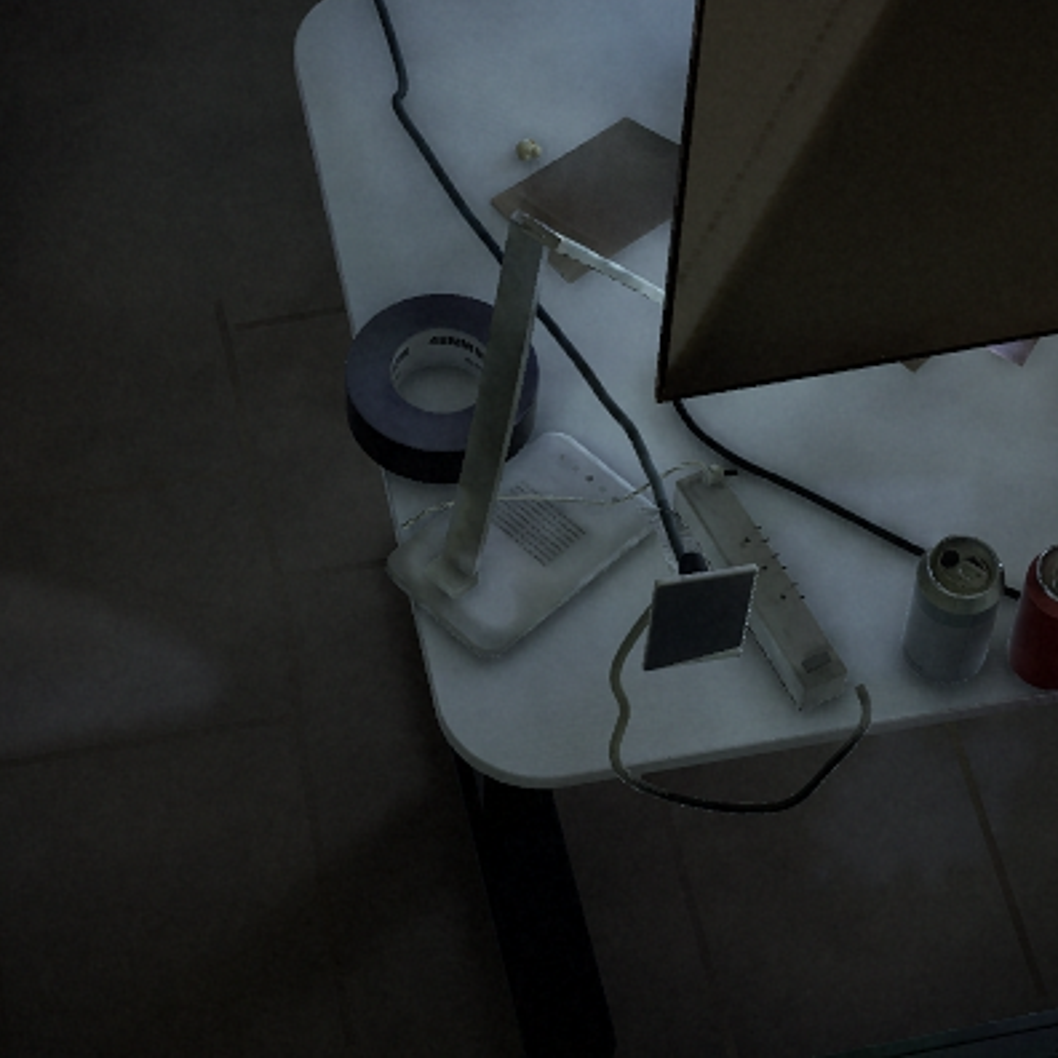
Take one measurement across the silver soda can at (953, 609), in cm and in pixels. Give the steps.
Real span ≈ 6.5 cm
Edge pixels: (911, 597), (995, 621)
Apparent span = √((995 − 911)² + (621 − 597)²) = 87 px
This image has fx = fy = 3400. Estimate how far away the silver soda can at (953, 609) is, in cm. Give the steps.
Distance from the camera = focal length × real span ÷ apparent span = 3400 × 6.5 ÷ 87 = 254.0 cm
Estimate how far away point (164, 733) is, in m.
3.367
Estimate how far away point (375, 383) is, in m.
2.643
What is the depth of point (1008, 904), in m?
3.335
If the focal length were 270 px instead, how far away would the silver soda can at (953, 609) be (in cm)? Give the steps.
Distance from the camera = focal length × real span ÷ apparent span = 270 × 6.5 ÷ 87 = 20.2 cm
